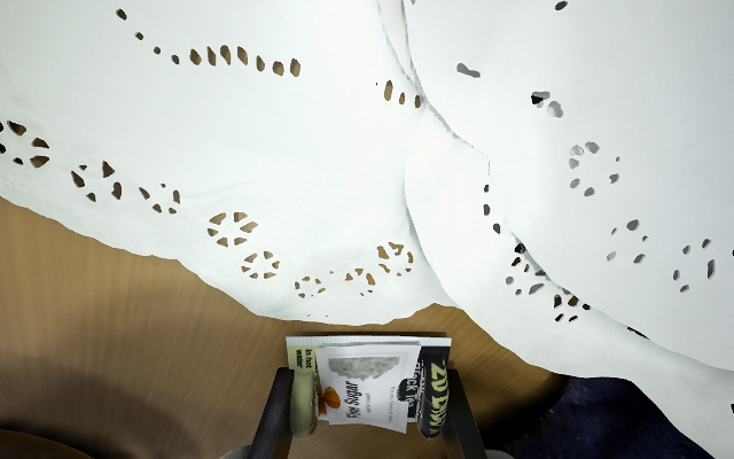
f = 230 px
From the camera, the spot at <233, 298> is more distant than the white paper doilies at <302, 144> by 0.03 m.
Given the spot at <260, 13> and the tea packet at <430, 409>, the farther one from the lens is the tea packet at <430, 409>.
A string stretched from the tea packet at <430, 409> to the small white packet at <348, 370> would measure 0.03 m.
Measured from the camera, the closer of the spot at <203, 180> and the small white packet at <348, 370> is the spot at <203, 180>.
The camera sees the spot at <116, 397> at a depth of 0.12 m.
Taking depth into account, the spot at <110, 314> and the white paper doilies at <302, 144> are 0.10 m apart.
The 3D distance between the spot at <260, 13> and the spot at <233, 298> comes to 0.08 m.
